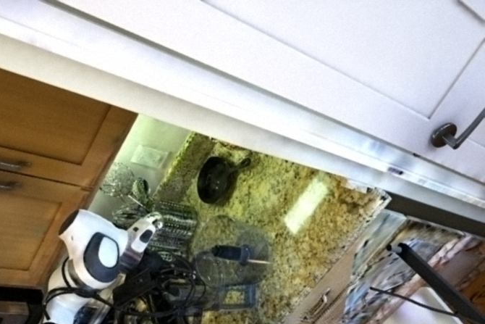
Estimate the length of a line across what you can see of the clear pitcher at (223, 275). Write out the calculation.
Physical size ≈ 24.5 cm
Opposite edges: (211, 305), (247, 224)
Apparent size = √((247 - 211)² + (305 - 224)²) = 89 px
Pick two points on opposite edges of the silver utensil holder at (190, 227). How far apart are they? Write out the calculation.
Physical size ≈ 11.6 cm
Opposite edges: (168, 236), (175, 202)
Apparent size = √((175 - 168)² + (236 - 202)²) = 35 px
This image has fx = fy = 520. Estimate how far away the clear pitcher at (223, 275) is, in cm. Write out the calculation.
Depth = focal length · physical size / apparent size = 520 · 24.5 / 89 = 143.1 cm
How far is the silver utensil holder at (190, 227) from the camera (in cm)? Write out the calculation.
Depth = focal length · physical size / apparent size = 520 · 11.6 / 35 = 172.3 cm
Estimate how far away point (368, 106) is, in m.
1.01
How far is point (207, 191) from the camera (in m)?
1.77
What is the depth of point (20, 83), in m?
1.08
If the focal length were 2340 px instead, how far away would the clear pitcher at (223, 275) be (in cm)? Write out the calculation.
Depth = focal length · physical size / apparent size = 2340 · 24.5 / 89 = 644.2 cm
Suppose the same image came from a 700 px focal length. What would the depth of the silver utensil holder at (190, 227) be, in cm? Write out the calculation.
Depth = focal length · physical size / apparent size = 700 · 11.6 / 35 = 232.0 cm
